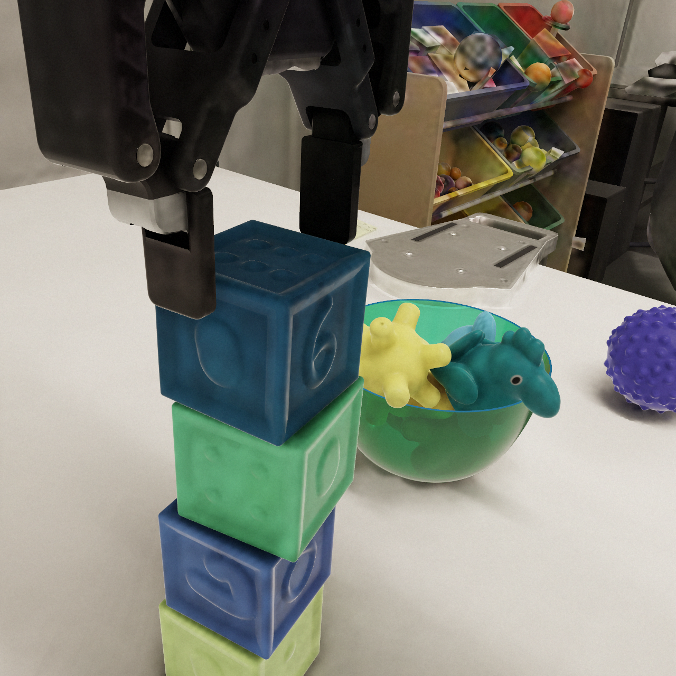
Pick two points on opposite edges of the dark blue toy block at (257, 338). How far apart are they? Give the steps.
Physical size ≈ 7.5 cm
Endpoints: (233, 427), (287, 229)
Size in pixels = √((287 − 233)² + (427 − 229)²) = 205 px
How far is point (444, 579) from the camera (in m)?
0.383
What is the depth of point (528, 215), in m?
1.902
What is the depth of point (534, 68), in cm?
153.0
